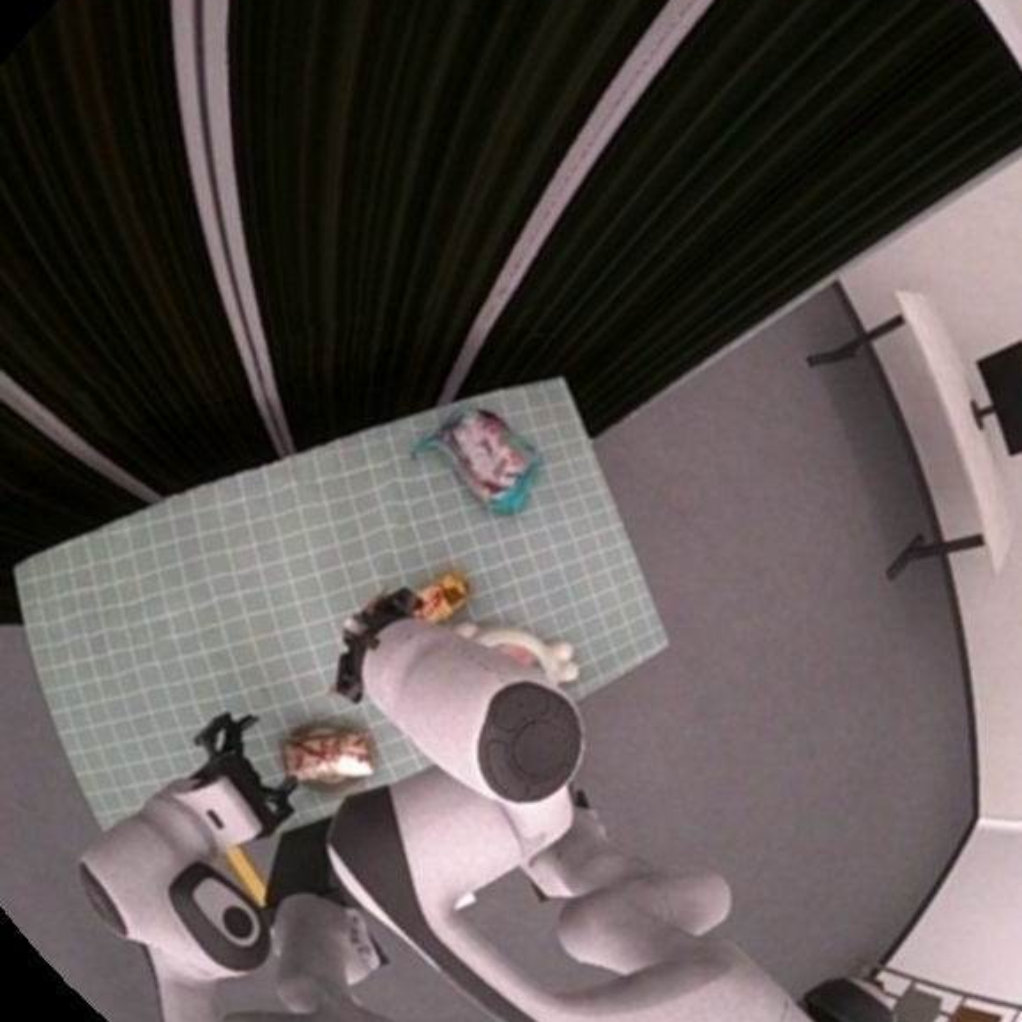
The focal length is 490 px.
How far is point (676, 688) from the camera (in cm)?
171.5
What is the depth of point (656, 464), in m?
1.927
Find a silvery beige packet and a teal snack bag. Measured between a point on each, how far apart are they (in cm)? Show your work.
Silvery beige packet: at (313, 752), depth ≈ 60.9 cm
Teal snack bag: at (503, 487), depth ≈ 87.1 cm
Offset in the image plane ≈ 50.1 cm
Depth offset = 87.1 - 60.9 = 26.2 cm
Distance = sqrt(offset in the image plane^2 + depth offset^2) = sqrt(50.1^2 + 26.2^2) = 56.5 cm
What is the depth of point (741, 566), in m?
1.990
